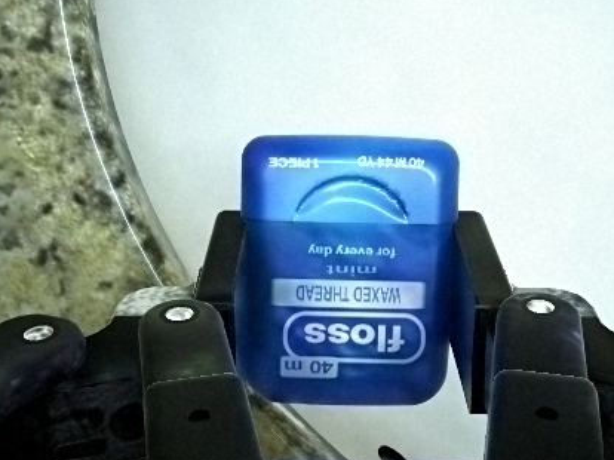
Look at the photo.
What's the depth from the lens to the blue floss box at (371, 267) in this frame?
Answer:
Roughly 5.9 inches.
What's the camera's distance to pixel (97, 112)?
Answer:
Roughly 9.5 inches.
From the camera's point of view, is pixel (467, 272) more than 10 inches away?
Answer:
No.
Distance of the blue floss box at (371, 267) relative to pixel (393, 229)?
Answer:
Roughly 0.3 inches.
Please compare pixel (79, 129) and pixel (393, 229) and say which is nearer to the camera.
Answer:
Pixel (393, 229).
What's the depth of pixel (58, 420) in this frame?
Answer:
Roughly 4.5 inches.
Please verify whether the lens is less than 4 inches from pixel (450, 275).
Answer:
No.
